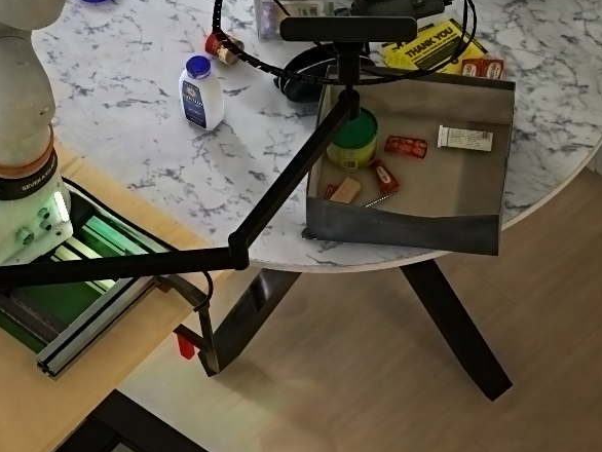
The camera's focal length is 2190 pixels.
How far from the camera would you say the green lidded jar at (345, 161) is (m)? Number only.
3.56

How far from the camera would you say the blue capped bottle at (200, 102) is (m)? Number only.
3.58

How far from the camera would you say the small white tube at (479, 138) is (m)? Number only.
3.57

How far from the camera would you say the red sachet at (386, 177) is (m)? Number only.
3.55

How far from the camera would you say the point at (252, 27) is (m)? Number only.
3.77

